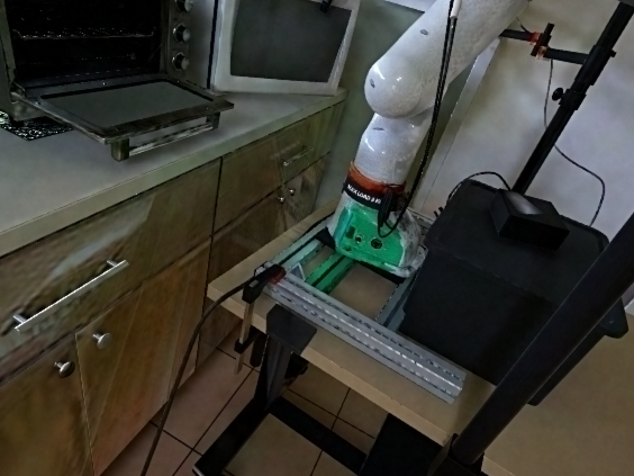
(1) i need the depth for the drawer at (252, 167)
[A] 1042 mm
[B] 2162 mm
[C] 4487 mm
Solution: [A]
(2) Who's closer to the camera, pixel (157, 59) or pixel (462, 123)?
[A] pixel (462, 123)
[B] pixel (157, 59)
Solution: [B]
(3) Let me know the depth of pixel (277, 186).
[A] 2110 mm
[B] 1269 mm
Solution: [B]
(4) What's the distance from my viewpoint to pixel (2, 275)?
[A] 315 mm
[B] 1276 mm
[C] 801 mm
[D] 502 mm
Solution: [D]
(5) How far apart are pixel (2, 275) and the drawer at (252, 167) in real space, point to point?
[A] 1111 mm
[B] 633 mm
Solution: [B]
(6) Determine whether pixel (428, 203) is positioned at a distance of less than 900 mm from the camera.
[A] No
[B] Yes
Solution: [A]
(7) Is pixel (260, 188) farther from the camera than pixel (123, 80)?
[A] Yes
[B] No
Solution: [A]
